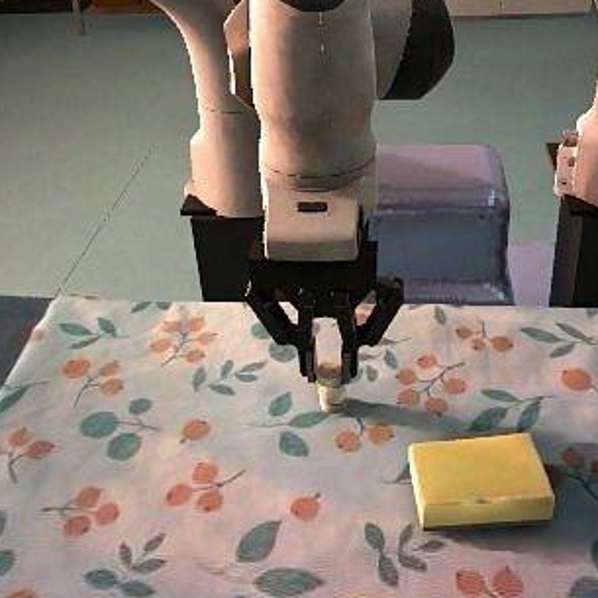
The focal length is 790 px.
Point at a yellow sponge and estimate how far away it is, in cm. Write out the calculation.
Pixel: (489, 467)
Edges: (414, 490), (546, 477)
Size in the image = sqrt((546 - 414)^2 + (490 - 477)^2) = 133 px
Real size ≈ 10.2 cm
Depth = focal length * real size / size in the image = 790 * 10.2 / 133 = 60.6 cm
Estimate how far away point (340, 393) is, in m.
0.703
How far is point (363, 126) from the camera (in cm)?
56.0
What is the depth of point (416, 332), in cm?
80.5
